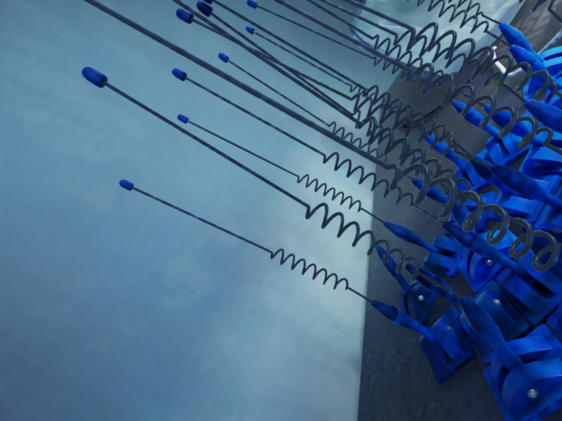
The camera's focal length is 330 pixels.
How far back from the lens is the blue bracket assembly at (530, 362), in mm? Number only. 161
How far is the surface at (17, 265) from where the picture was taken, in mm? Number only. 287
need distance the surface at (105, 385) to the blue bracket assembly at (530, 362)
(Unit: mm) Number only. 278
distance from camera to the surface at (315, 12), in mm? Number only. 1347
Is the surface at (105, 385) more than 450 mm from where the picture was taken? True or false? false
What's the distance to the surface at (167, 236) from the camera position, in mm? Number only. 367
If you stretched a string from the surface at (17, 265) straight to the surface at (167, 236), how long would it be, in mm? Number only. 131
